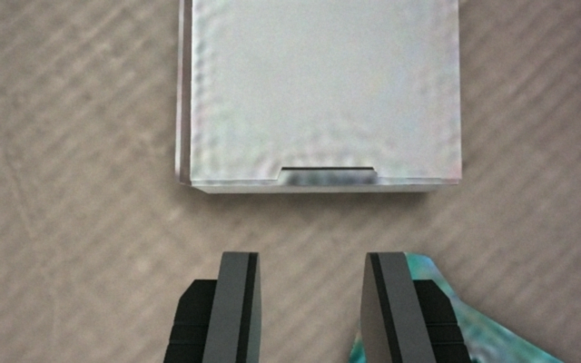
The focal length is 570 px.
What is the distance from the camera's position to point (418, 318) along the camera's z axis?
9.3 centimetres

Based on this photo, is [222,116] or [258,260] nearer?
[258,260]

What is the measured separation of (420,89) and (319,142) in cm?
4.0

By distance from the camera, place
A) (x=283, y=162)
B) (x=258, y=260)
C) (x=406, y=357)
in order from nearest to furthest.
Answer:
(x=406, y=357) < (x=258, y=260) < (x=283, y=162)

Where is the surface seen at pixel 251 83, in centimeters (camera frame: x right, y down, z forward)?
(-1.3, -3.3, 19.3)

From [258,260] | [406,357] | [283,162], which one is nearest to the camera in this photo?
[406,357]

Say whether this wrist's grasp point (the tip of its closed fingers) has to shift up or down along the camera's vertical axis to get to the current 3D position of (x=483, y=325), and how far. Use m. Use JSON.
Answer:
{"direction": "down", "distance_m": 0.031}

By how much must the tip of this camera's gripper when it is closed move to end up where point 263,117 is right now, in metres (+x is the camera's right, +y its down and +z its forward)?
(-0.013, -0.046, 0.083)

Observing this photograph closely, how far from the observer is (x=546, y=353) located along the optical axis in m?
0.221

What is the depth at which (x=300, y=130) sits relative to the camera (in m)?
0.193

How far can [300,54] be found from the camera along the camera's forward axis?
0.195 metres

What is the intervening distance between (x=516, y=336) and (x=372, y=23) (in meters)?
0.132

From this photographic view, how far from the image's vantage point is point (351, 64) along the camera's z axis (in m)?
0.195

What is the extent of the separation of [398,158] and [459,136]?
2.3 centimetres

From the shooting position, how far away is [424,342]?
8.9cm

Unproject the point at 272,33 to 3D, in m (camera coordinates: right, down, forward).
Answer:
(-0.006, -0.051, 0.195)

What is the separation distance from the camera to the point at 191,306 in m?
0.101

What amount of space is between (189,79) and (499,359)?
157 millimetres

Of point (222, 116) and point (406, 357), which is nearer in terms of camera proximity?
point (406, 357)

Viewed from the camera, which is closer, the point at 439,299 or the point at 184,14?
the point at 439,299

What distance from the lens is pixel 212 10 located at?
195mm

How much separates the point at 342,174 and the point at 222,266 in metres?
0.097

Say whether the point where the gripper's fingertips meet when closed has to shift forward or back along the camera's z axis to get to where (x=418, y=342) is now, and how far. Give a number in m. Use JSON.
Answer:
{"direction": "back", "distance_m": 0.020}

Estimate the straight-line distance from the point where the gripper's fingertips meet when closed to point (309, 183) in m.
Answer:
0.088

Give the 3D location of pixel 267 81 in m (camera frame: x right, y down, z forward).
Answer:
(-0.008, -0.034, 0.193)

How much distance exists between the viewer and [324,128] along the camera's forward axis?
0.193 m

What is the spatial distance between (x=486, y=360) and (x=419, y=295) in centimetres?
13.1
